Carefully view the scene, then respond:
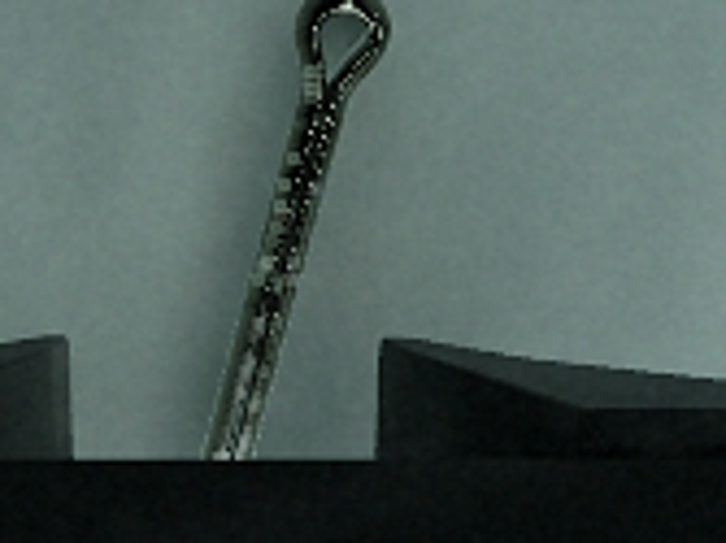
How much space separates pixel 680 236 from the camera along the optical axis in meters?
0.187

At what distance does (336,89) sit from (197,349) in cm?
3.1

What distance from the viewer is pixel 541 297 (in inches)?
7.41

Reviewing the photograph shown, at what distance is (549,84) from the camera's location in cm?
18.0

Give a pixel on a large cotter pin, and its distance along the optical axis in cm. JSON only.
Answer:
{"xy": [254, 332], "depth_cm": 18.3}

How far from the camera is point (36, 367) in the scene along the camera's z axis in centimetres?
13.8

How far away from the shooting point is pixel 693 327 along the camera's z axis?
19.1 cm

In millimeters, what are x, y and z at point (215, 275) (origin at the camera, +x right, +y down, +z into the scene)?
(-14, 0, 185)

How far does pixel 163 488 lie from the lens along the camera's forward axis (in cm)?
8.4

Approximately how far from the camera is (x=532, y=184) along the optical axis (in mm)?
184

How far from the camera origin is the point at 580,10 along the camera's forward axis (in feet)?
0.581

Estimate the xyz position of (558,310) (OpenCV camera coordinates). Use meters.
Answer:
(0.019, 0.004, 0.189)
